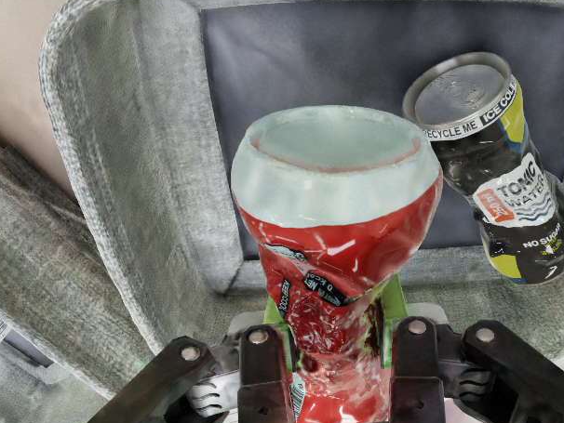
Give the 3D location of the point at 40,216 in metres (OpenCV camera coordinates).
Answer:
(-0.151, 0.005, 0.253)

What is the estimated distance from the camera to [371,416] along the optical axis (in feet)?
0.481

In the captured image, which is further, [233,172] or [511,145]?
[511,145]

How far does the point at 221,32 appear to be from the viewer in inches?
7.93

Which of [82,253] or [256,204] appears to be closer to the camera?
[256,204]

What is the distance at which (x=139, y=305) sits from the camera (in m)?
0.203

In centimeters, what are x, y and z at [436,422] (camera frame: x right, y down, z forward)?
(3.1, 4.4, 8.2)

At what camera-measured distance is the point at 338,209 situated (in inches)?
3.33

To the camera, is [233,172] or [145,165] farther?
[145,165]

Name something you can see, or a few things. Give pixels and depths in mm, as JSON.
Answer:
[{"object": "black crumpled can", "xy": [457, 116], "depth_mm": 171}]

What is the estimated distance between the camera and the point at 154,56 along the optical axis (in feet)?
0.650

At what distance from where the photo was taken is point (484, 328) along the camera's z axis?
10.8cm

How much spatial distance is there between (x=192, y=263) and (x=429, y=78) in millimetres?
177

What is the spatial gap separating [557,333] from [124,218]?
0.264m

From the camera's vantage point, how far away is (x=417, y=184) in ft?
0.294

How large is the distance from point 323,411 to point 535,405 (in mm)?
74

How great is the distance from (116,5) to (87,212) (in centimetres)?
8.5

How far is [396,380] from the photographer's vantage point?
0.095 metres
